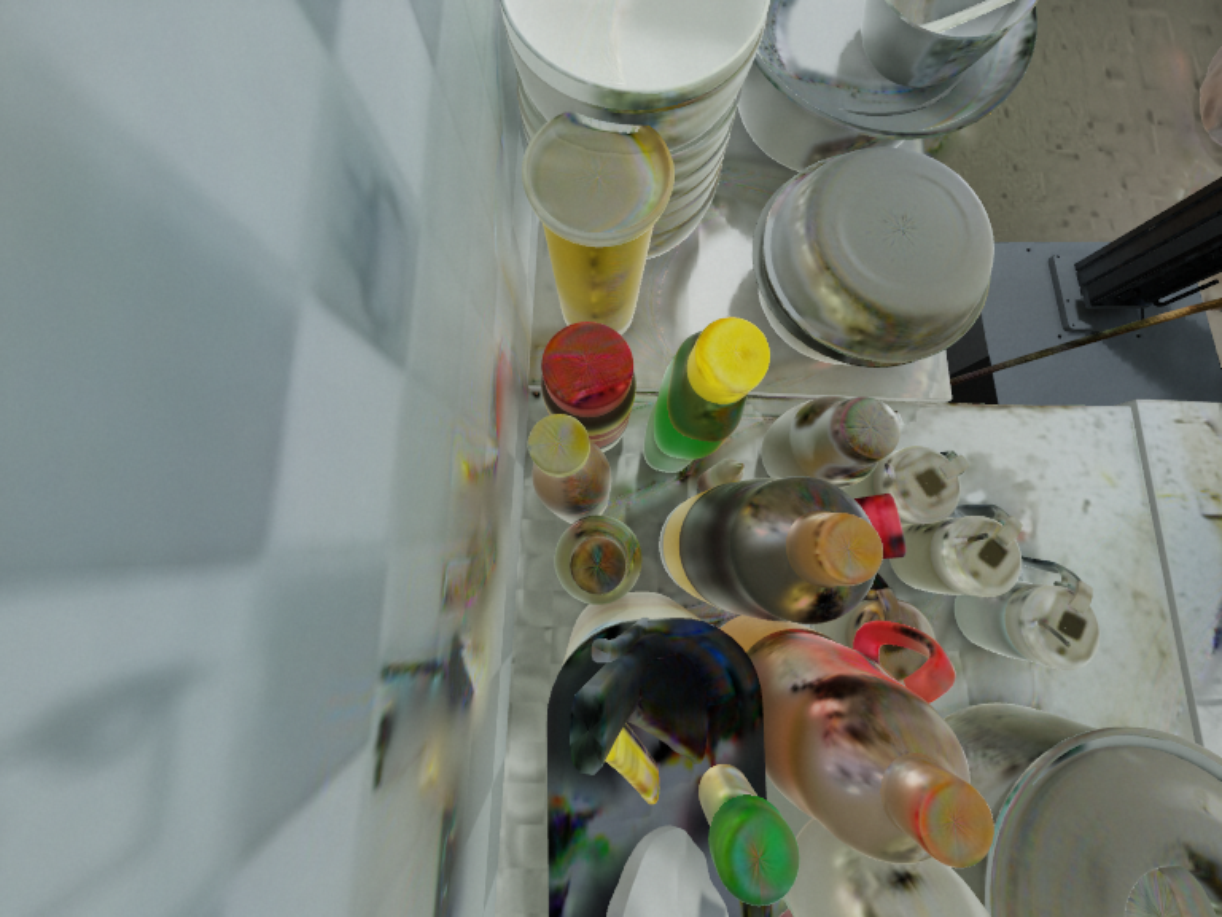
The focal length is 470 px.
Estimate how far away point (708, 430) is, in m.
0.345
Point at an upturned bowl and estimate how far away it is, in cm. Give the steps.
Position in the image: (895, 249)
Edges: (879, 146), (879, 362)
Span in pixels = 362 - 146 = 216 px
Physical span ≈ 21.2 cm
Distance from the camera = focal length · physical span / span in pixels = 470 · 21.2 / 216 = 46.1 cm
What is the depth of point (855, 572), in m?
0.231
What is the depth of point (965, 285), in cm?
44.4
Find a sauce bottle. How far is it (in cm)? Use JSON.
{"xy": [817, 757], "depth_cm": 26.5}
